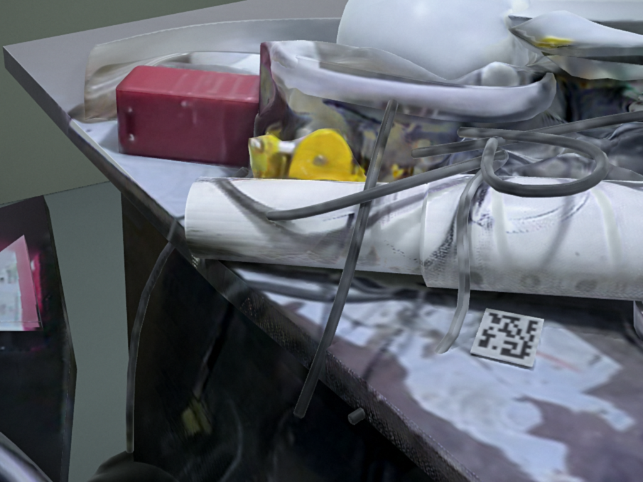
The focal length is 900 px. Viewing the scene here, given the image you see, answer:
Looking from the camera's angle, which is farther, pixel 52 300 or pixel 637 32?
pixel 52 300

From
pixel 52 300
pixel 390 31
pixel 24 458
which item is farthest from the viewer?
pixel 52 300

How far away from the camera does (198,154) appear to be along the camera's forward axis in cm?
52.3

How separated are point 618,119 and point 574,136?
0.052m

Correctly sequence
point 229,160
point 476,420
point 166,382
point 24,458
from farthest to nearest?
point 166,382, point 24,458, point 229,160, point 476,420

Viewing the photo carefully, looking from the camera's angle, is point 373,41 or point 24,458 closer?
point 373,41

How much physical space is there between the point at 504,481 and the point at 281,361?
0.333 meters

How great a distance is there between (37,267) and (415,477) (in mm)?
321

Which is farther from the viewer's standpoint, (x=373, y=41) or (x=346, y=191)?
(x=373, y=41)

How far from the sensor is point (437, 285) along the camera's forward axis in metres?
0.402

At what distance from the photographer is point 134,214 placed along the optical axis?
2.365ft

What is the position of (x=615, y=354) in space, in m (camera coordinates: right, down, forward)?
(0.124, 0.048, 0.381)

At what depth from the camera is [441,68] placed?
0.461 meters

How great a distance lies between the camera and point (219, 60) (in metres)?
0.546

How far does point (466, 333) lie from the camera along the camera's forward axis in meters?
0.388

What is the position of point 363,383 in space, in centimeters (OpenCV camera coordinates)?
(1.7, 5.6, 35.5)

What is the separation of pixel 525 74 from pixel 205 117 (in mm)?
177

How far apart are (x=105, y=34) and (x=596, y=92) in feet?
1.400

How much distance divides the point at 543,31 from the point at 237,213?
0.172 m

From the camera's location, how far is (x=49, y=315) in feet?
2.167

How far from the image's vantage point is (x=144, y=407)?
0.810m

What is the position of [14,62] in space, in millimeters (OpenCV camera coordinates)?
(-229, -133, 675)

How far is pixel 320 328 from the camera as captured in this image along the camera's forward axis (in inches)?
15.13
